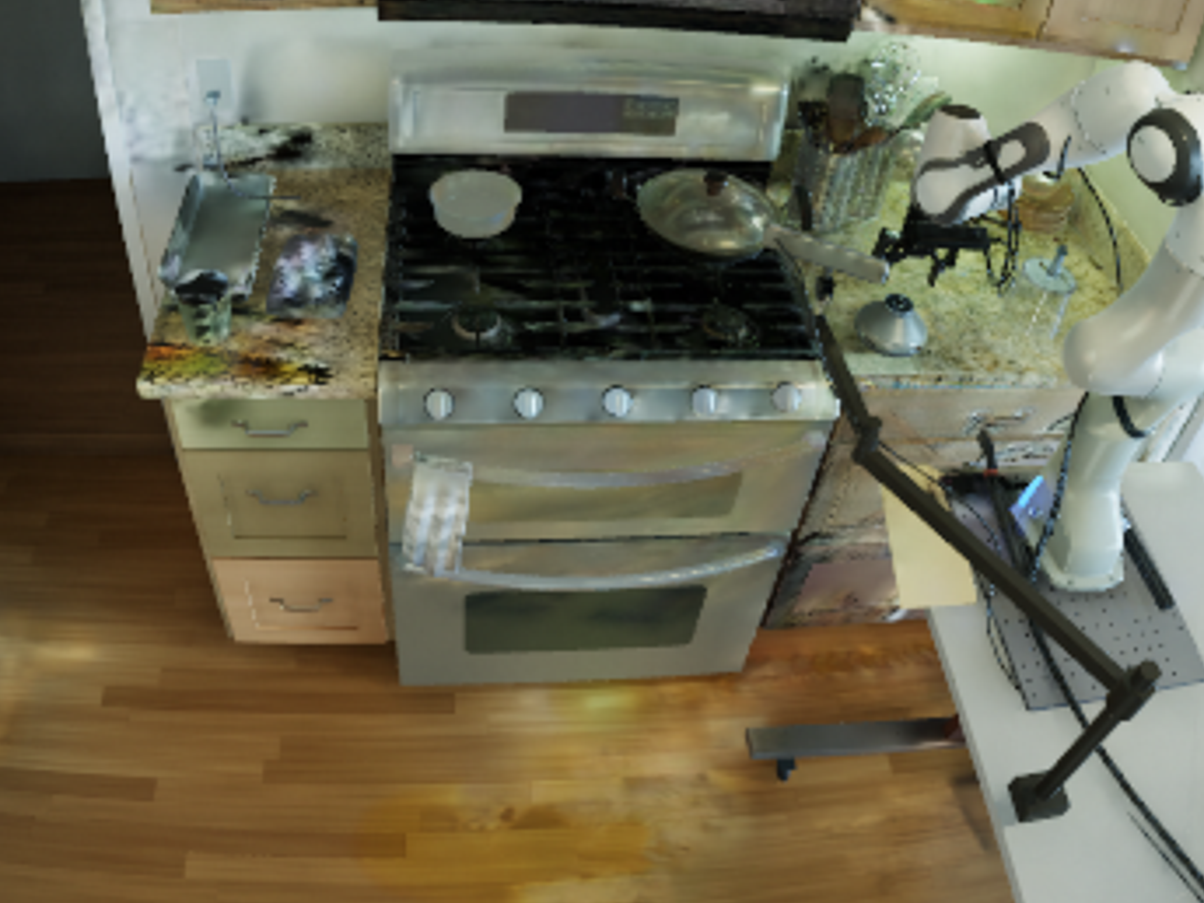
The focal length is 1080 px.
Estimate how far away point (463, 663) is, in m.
2.186
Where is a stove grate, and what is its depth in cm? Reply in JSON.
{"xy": [393, 323], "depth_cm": 178.1}
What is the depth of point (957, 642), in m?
1.413
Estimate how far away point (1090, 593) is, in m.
1.463
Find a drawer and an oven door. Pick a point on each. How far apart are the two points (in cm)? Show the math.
Drawer: pixel (316, 593), depth ≈ 211.5 cm
Oven door: pixel (558, 481), depth ≈ 169.0 cm
Difference in the image plane ≈ 55.9 cm
Depth difference = 211.5 - 169.0 = 42.5 cm
Straight-line distance = sqrt(difference in the image plane^2 + depth difference^2) = sqrt(55.9^2 + 42.5^2) = 70.2 cm
